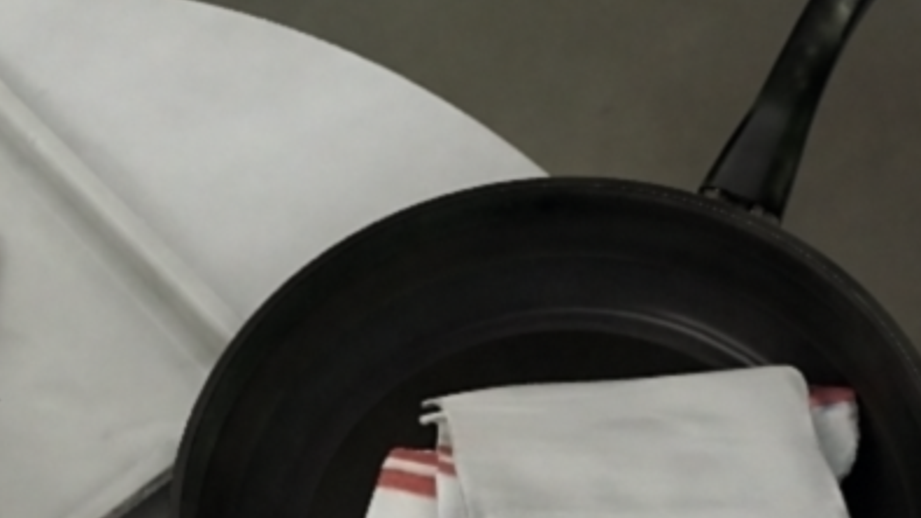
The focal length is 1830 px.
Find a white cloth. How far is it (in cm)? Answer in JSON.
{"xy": [516, 479], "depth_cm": 67.5}
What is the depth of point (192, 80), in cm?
93.4
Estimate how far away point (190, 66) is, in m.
0.940
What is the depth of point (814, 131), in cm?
178.1
